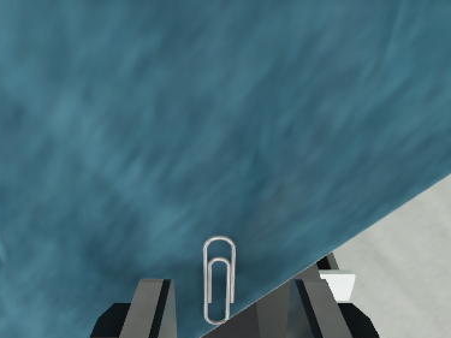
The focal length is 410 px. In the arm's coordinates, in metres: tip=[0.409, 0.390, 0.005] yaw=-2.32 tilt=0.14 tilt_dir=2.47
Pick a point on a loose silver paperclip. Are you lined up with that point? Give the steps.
Loose silver paperclip: pixel (206, 283)
Spot straight below the gripper: (230, 278)
Offset right in the picture ≈ -0.006 m
Offset up in the picture ≈ 0.000 m
Picture right, in the arm's axes = (cos(yaw), sin(yaw)) = (cos(-2.32), sin(-2.32)) = (-0.681, -0.732)
Picture up, in the arm's axes = (-sin(yaw), cos(yaw)) = (0.732, -0.681)
Move = offset right × picture right + offset up × picture up = -0.006 × (-0.681, -0.732) + 0.000 × (0.732, -0.681) = (0.004, 0.004) m
New position = tip + move = (0.409, 0.390) + (0.004, 0.004) = (0.413, 0.394) m
Distance to move = √(0.004² + 0.004²) = 0.006 m
Lined up (within 0.02 m)? 0.006 < 0.02, so yes
